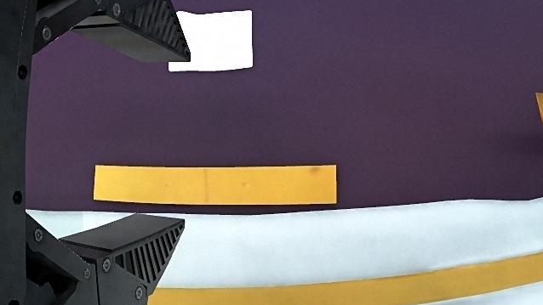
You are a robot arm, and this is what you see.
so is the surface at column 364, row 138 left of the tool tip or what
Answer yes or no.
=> no
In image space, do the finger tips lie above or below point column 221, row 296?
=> above
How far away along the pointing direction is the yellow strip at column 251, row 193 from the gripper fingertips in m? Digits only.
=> 0.069
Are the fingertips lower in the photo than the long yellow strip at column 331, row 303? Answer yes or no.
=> no
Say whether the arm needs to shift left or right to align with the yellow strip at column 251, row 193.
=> right
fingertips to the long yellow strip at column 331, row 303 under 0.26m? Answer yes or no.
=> yes
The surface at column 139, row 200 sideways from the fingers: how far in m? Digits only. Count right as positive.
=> -0.050
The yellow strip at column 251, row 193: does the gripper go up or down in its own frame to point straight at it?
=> down
